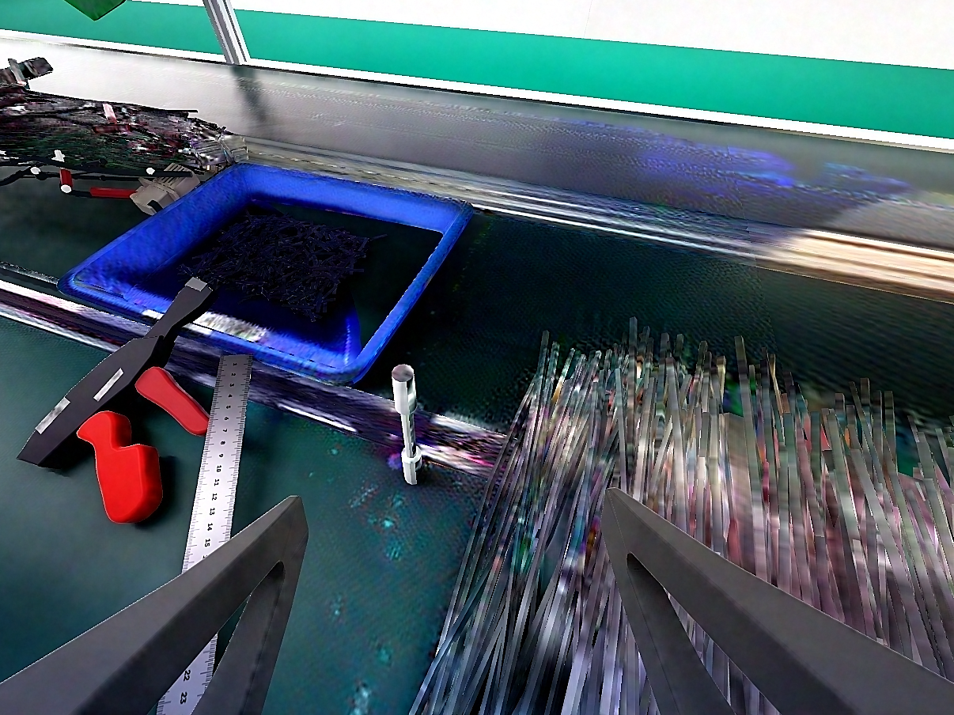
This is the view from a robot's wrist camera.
From what the wrist cam shows, up or down to be dead-on the steel ruler at x=202, y=528?
Down
How far are you from point x=194, y=667? Measure from the fingertips.
25.0 cm
fingertips to point x=110, y=448 under 70 cm? Write 1 for yes and 0 for no.
1
How far in front of the end effector tip, along its axis, is the steel ruler at x=202, y=528?
12.1 cm
Is point x=861, y=405 less than 10 cm away from the gripper tips or not? Write 1 for yes and 0 for no.
0
Relative to my gripper, is the steel ruler at x=202, y=528 on the left or the right?
Left
